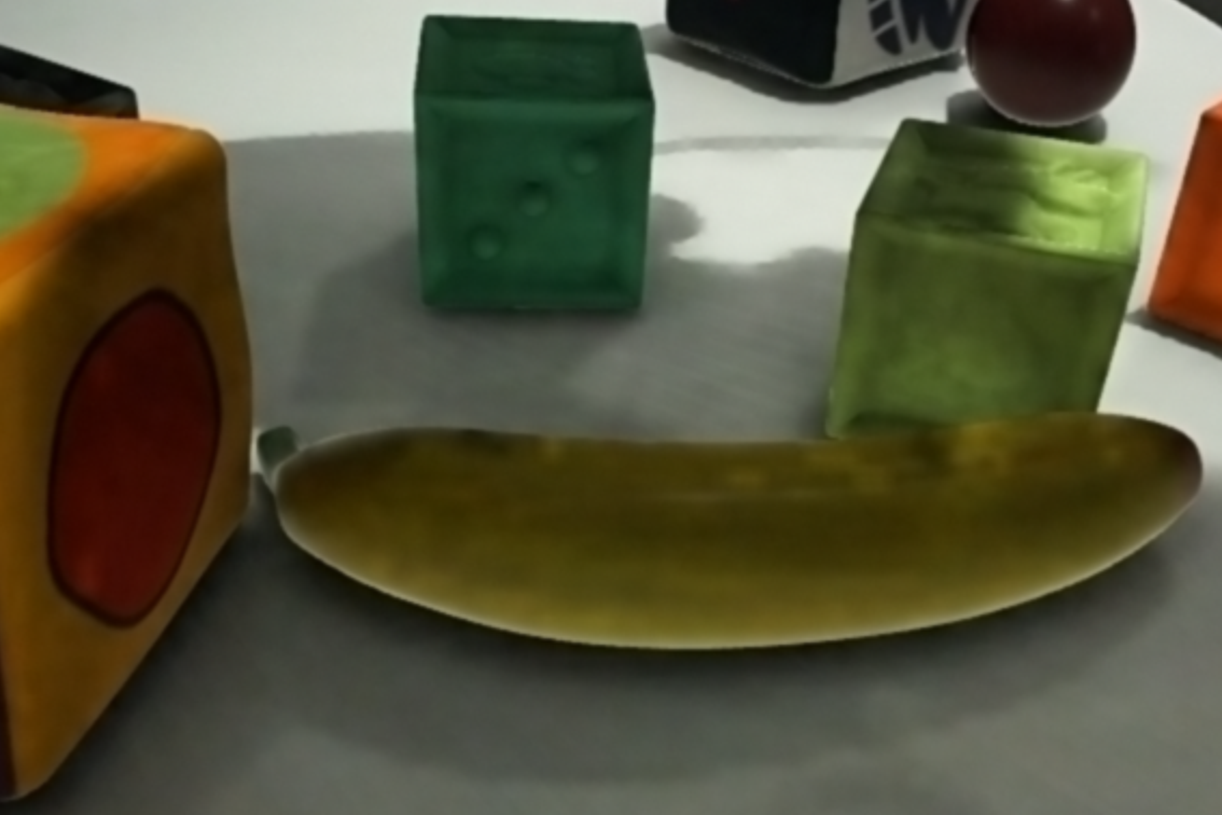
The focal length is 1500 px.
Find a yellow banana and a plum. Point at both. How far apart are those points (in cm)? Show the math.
Yellow banana: pixel (617, 581), depth ~ 24.3 cm
Plum: pixel (1054, 9), depth ~ 44.4 cm
Difference in the image plane ~ 20.8 cm
Depth difference = 44.4 - 24.3 = 20.1 cm
Straight-line distance = sqrt(difference in the image plane**2 + depth difference**2) = sqrt(20.8**2 + 20.1**2) = 28.9 cm
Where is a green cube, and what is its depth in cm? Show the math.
Pixel: (563, 214)
Opposite edges: (529, 308), (536, 19)
Size in the image = sqrt((536 - 529)**2 + (308 - 19)**2) = 289 px
True size ~ 7.4 cm
Depth = focal length * true size / size in the image = 1500 * 7.4 / 289 = 38.4 cm
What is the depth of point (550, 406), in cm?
33.0
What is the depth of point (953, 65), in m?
0.523
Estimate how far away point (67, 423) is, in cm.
20.9
